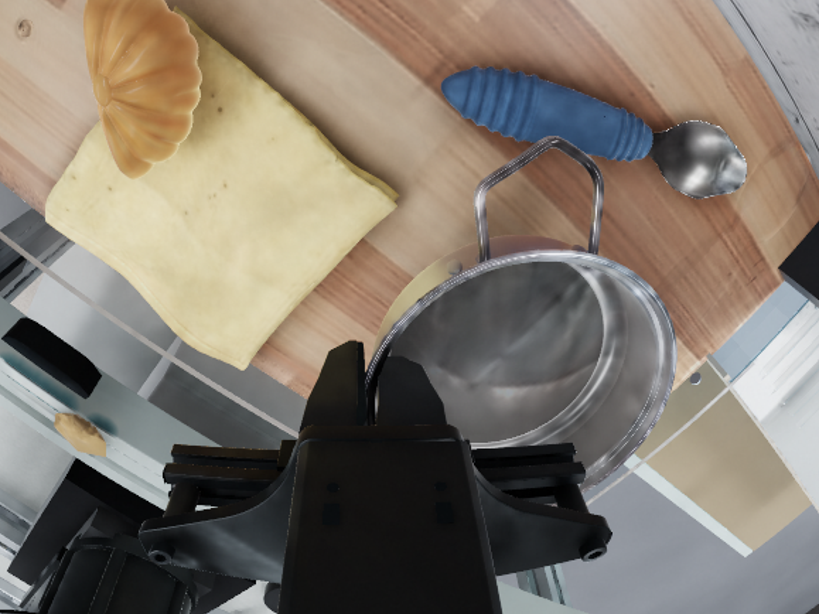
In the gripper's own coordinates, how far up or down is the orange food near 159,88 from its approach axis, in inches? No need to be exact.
up: 3 in
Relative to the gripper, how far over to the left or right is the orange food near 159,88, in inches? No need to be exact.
left: 2 in
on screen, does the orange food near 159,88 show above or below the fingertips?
above
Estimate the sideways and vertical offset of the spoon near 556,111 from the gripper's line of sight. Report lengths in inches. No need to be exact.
right: 2 in / up: 3 in
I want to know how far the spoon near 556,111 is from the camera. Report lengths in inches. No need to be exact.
7 in
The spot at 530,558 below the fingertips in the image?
yes
